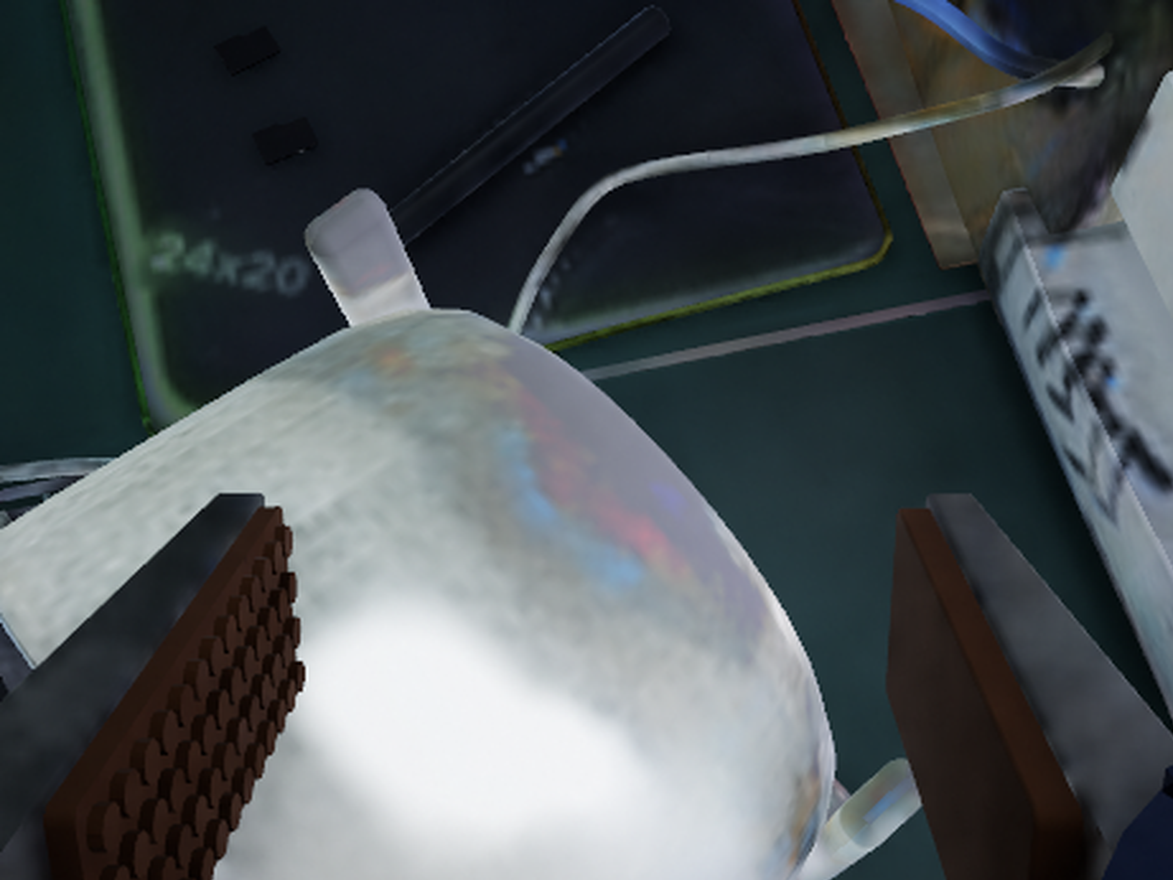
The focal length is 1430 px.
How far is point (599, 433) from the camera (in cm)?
17.1
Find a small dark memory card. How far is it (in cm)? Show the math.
Location: (255, 52)
Edges: (222, 61), (272, 36)
Apparent span = √((272 − 222)² + (61 − 36)²) = 56 px
True span ≈ 1.5 cm
Depth = focal length × true span / apparent span = 1430 × 1.5 / 56 = 38.3 cm
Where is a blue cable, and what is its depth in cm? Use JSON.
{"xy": [1001, 52], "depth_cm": 30.9}
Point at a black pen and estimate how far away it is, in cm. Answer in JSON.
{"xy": [410, 222], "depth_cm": 36.2}
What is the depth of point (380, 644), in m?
0.150
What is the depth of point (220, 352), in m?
0.358
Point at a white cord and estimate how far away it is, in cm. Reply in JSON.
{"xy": [868, 133], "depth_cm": 31.5}
